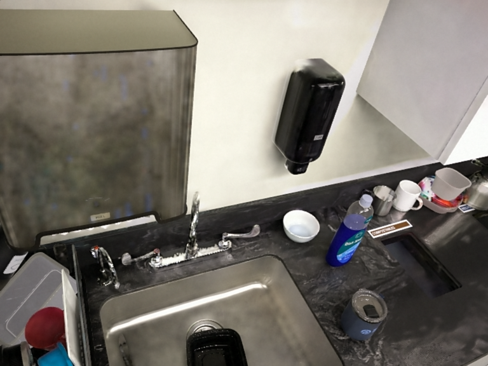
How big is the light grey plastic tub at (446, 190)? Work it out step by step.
Physical span ≈ 12.2 cm
Edge pixels: (439, 197), (458, 172)
Span in pixels = sqrt((458 - 439)^2 + (197 - 172)^2) = 31 px
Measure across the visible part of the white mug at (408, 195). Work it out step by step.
Physical span ≈ 11.2 cm
Edge pixels: (405, 211), (411, 181)
Span in pixels = sqrt((411 - 405)^2 + (211 - 181)^2) = 31 px
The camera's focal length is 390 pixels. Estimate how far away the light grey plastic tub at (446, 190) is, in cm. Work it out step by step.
Distance from the camera = focal length * physical span / span in pixels = 390 * 12.2 / 31 = 153.5 cm
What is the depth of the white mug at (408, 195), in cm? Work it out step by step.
Distance from the camera = focal length * physical span / span in pixels = 390 * 11.2 / 31 = 140.9 cm
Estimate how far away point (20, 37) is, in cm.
51.1
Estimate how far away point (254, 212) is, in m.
1.217
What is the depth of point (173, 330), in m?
1.108
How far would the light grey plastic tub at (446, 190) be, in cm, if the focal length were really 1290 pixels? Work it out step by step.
Distance from the camera = focal length * physical span / span in pixels = 1290 * 12.2 / 31 = 507.7 cm
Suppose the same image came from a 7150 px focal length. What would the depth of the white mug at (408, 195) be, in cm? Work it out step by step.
Distance from the camera = focal length * physical span / span in pixels = 7150 * 11.2 / 31 = 2583.2 cm
